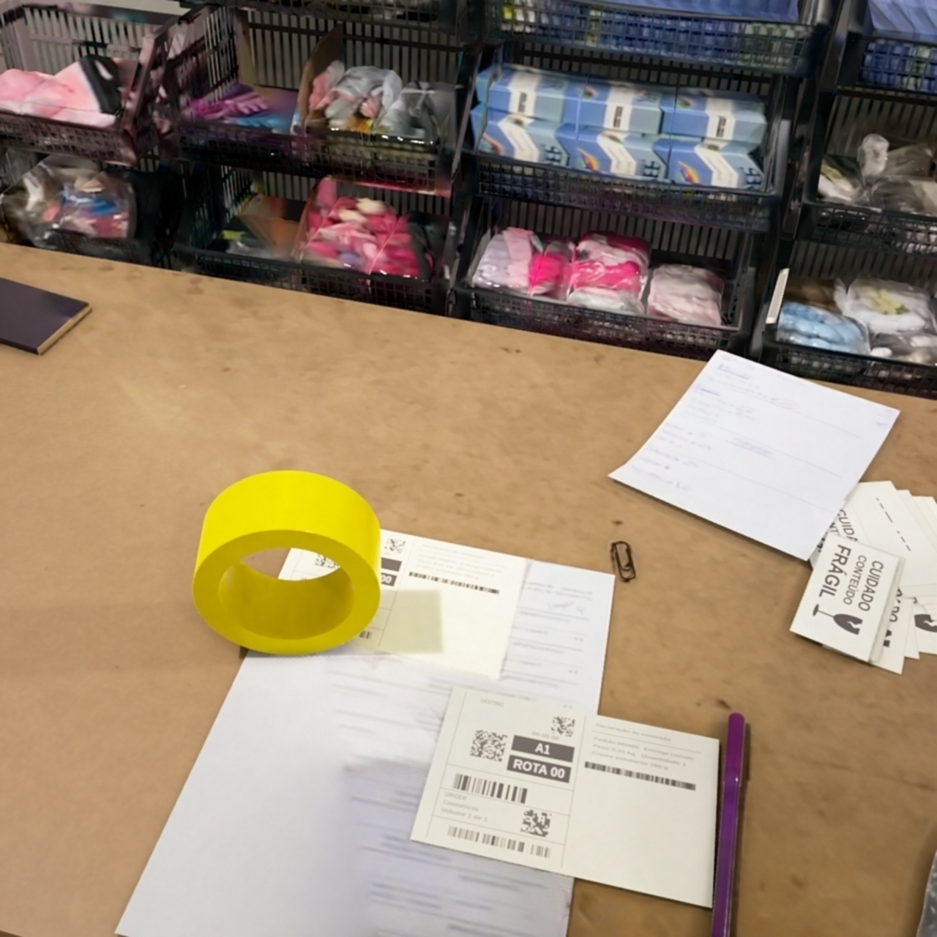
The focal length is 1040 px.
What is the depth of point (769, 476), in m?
0.770
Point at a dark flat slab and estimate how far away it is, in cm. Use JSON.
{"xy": [24, 319], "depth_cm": 87.5}
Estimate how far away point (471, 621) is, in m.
0.652
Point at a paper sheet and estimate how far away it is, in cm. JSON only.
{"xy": [739, 449], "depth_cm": 79.3}
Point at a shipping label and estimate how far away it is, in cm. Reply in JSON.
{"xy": [537, 768], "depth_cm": 57.2}
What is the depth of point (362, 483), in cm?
75.0
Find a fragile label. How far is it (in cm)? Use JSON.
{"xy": [840, 615], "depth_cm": 66.6}
